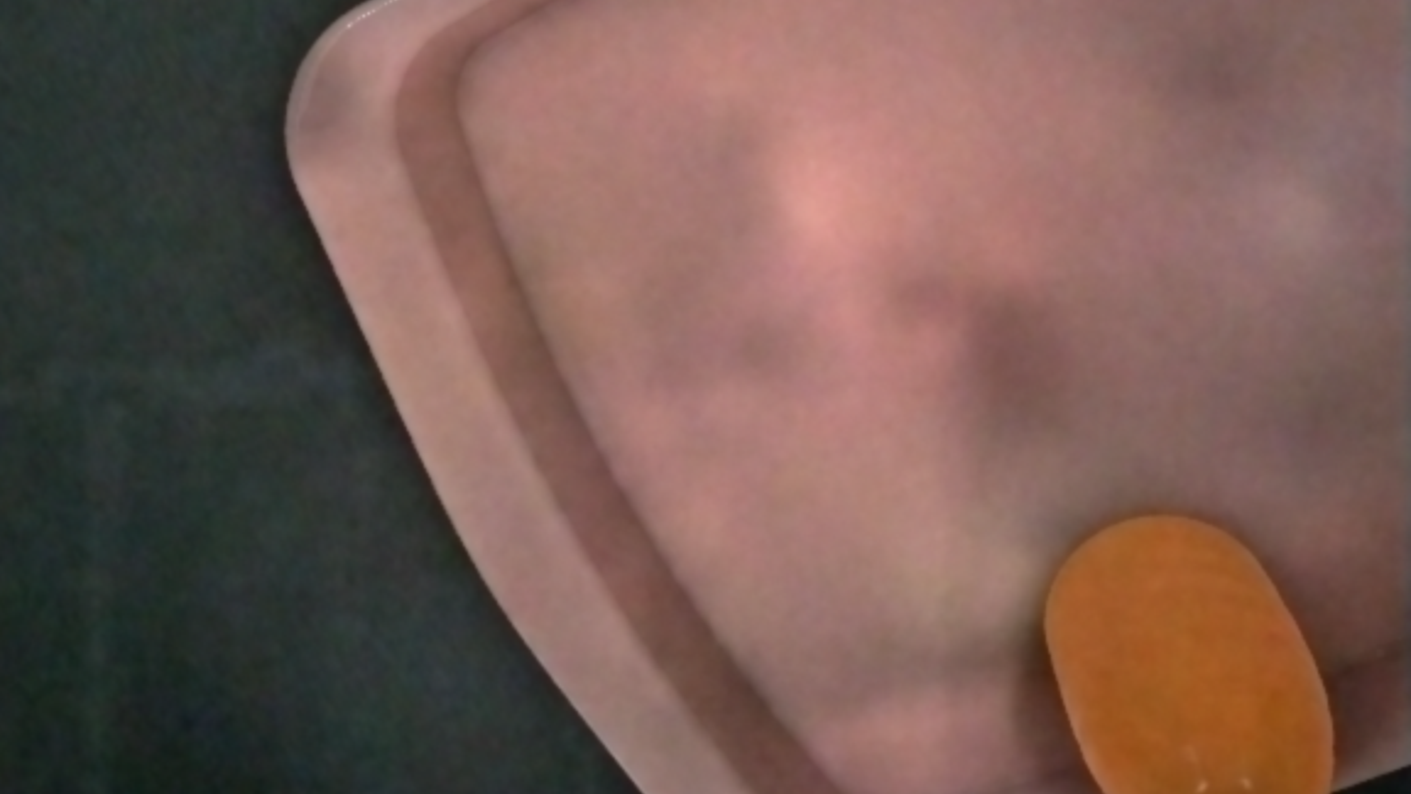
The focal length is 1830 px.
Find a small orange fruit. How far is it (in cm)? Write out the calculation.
Position in the image: (1216, 692)
Opposite edges: (1078, 740), (1312, 654)
Span in the image = sqrt((1312 - 1078)**2 + (740 - 654)**2) = 249 px
Real span ~ 3.0 cm
Depth = focal length * real span / span in the image = 1830 * 3.0 / 249 = 22.0 cm
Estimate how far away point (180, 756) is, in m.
0.266
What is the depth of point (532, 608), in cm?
23.7
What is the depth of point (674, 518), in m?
0.244
